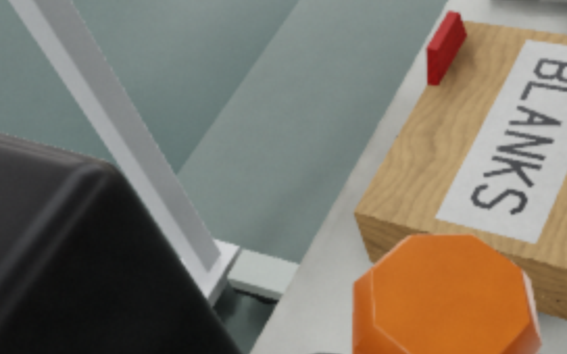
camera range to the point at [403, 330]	8.8 centimetres
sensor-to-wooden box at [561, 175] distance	38.9 centimetres
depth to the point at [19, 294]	52.0 centimetres
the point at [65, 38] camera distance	109.1 centimetres
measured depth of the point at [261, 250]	158.2 centimetres
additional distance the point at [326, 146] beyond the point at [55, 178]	115.2 centimetres
